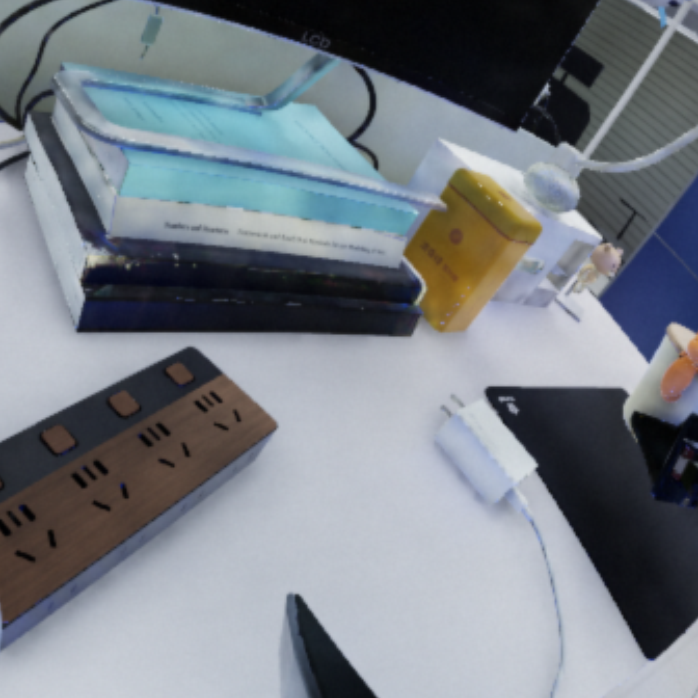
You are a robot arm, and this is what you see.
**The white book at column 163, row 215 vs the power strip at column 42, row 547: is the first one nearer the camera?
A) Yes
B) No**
B

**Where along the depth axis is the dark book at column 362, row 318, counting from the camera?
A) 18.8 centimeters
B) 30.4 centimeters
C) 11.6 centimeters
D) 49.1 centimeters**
D

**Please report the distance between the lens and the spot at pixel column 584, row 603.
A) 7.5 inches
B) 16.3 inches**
B

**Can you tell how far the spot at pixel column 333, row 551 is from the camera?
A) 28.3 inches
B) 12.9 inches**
B

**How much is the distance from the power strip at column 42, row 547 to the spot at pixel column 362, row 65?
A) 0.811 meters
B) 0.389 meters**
B

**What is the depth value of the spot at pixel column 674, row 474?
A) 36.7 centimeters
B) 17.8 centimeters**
A

